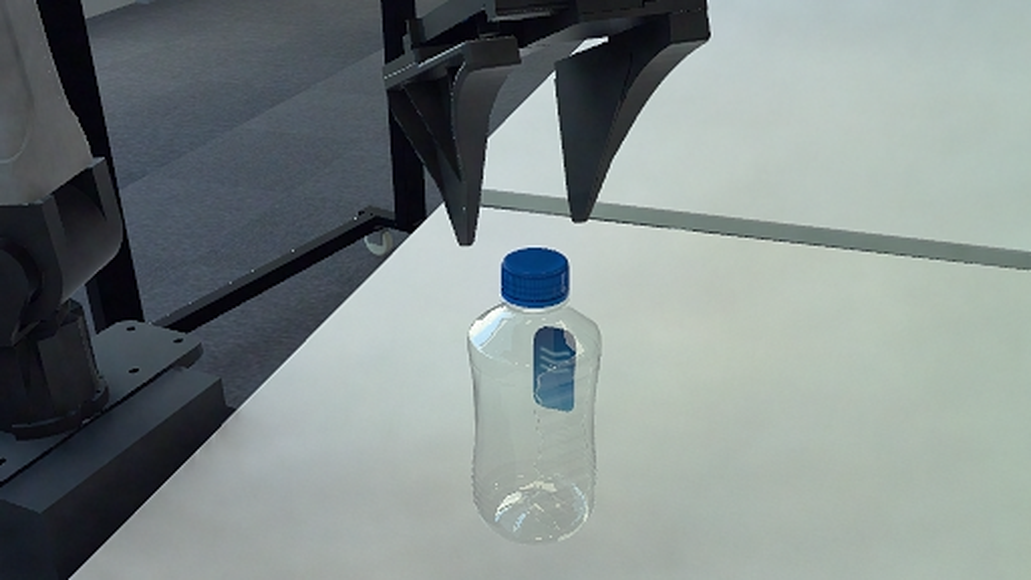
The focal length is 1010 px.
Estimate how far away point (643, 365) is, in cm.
66.5
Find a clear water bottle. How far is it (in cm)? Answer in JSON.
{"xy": [546, 381], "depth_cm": 45.7}
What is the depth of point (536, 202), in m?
0.940
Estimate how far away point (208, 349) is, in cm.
217.5
